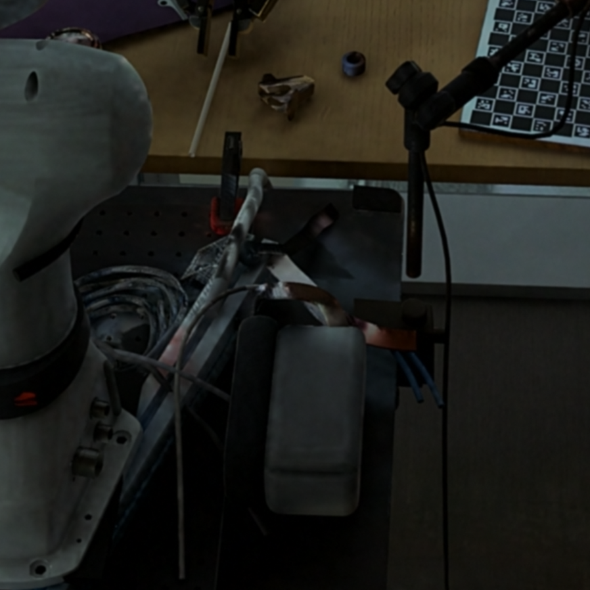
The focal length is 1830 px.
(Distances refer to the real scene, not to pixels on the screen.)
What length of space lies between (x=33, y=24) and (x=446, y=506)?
26.06 inches

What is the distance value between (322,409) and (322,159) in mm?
378

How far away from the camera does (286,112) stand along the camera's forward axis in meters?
1.783

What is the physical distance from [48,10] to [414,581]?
34.07 inches

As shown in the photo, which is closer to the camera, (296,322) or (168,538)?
(168,538)

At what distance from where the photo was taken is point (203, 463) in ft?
4.911

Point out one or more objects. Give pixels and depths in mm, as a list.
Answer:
- plastic straw [214, 83]: 1831 mm
- staple remover [301, 92]: 1794 mm
- grey cable [111, 347]: 1544 mm
- grey rounded box [323, 434]: 1434 mm
- thick cable [255, 182]: 1694 mm

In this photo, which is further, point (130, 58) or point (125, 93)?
point (130, 58)

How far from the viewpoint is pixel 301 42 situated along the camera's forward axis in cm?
187.7

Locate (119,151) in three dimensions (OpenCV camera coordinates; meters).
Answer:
(-0.113, -0.093, 1.187)

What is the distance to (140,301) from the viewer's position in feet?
5.255

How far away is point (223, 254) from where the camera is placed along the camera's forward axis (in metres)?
1.580

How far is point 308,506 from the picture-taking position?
1441 mm

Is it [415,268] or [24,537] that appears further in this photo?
[415,268]

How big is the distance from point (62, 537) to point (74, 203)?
0.302 m

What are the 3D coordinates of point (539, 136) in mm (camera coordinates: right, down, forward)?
(198, -128, 1477)

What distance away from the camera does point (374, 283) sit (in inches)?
64.61

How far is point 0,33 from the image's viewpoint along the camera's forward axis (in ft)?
6.218
